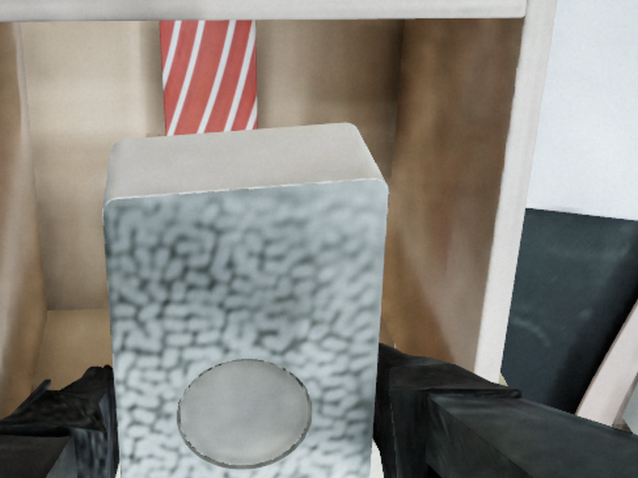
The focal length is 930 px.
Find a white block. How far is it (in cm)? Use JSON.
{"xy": [257, 410], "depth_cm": 13.1}
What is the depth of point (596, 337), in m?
0.311
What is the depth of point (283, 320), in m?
0.125
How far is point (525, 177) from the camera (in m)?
0.179
